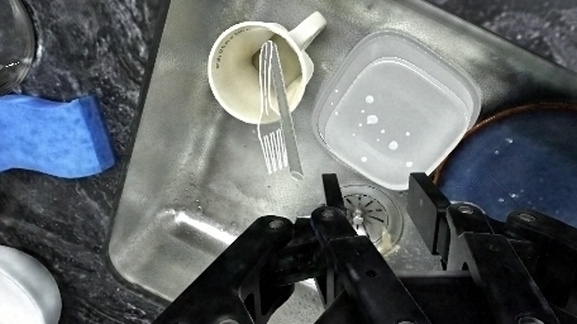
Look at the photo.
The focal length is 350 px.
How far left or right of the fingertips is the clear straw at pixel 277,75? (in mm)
The TCP must translate sideways to align with the clear straw at pixel 277,75, by 57 mm to the left.
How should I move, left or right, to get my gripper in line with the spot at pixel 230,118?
To bring the tool in line with the spot at pixel 230,118, nudge it left.
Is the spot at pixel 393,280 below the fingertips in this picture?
Yes.
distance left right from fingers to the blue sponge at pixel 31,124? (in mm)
The left/right gap between the gripper fingers and the blue sponge at pixel 31,124 measures 273 mm to the left.
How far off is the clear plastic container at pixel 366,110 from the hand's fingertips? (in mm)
The gap from the gripper tips to the clear plastic container at pixel 366,110 is around 212 mm.
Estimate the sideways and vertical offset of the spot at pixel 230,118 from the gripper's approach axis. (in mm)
To center the spot at pixel 230,118 on the tool axis, the gripper moves 126 mm to the left and 32 mm down.
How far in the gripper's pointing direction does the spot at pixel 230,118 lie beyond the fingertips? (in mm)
The approach-axis offset between the TCP and the spot at pixel 230,118 is 293 mm.
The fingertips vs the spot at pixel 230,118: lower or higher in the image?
In the image, the fingertips appear lower than the spot at pixel 230,118.
